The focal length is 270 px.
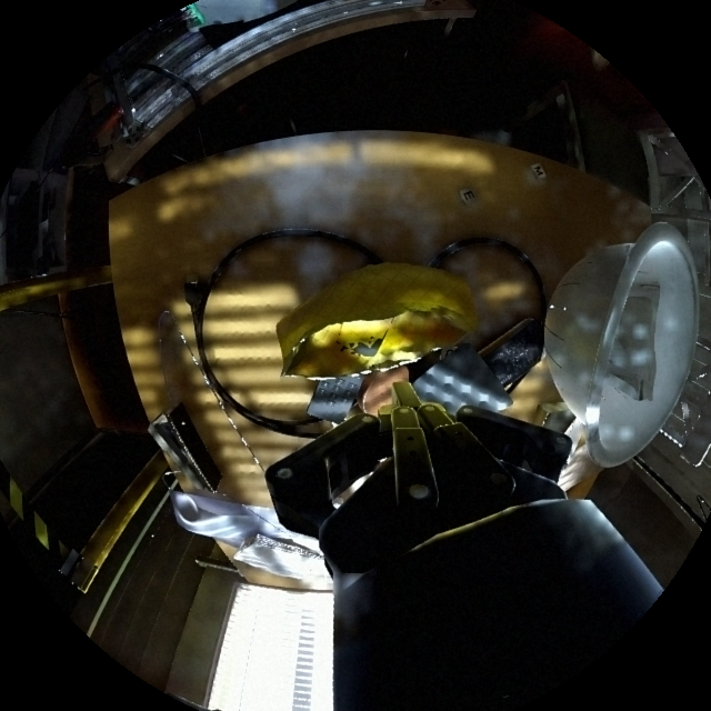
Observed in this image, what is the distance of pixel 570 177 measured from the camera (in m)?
0.221

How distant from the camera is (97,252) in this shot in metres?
0.869

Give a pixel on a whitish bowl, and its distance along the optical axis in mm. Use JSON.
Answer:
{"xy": [601, 288], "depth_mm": 155}

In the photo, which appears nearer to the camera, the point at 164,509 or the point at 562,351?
the point at 562,351

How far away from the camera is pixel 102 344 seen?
1.036 m

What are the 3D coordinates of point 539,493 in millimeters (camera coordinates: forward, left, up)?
(64, -59, -45)

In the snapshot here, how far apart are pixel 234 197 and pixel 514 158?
0.332m

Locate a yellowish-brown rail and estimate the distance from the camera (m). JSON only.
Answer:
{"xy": [76, 279], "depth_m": 0.466}

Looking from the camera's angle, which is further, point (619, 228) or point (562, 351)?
point (619, 228)

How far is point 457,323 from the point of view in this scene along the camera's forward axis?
0.851 feet

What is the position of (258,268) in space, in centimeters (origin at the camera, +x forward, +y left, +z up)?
(26.5, 10.5, 9.4)

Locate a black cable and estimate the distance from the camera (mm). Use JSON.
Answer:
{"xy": [194, 300], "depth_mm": 261}

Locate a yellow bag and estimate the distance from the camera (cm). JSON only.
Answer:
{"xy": [416, 291], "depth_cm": 23.9}

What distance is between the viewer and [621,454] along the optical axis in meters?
0.177

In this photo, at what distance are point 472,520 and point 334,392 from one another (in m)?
0.236

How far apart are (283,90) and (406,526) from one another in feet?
1.793

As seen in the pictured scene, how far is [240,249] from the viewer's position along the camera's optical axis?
0.250 metres

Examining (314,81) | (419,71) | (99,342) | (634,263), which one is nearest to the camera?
(634,263)

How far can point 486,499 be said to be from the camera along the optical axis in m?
0.065

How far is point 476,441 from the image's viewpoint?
87 mm

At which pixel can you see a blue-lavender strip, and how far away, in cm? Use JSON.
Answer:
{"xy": [234, 528], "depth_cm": 38.1}

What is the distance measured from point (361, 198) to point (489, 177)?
15.3cm
